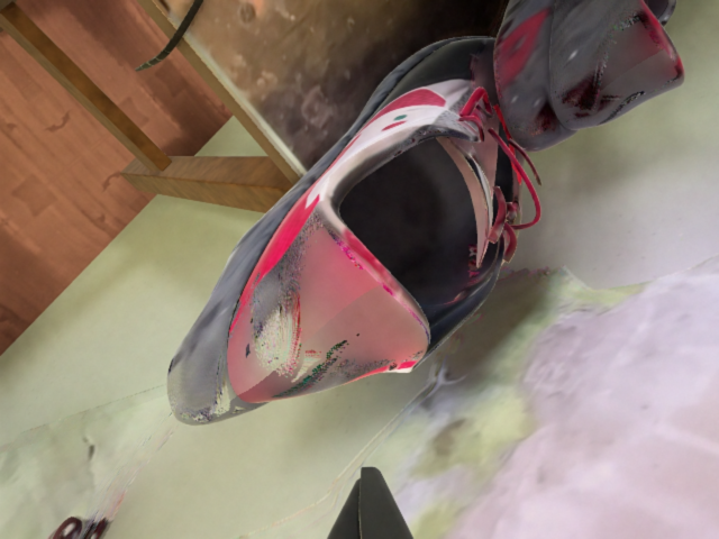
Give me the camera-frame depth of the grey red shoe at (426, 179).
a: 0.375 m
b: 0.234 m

a

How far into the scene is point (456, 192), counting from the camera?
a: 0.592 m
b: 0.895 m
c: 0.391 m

c

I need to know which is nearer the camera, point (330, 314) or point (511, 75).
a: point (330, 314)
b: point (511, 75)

a

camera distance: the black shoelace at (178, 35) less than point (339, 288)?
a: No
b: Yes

a

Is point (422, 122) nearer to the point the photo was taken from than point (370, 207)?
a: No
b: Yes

b

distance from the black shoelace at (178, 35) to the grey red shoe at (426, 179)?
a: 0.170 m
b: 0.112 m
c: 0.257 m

a

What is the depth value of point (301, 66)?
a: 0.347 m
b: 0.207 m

a

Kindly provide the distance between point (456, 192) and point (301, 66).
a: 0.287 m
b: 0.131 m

b

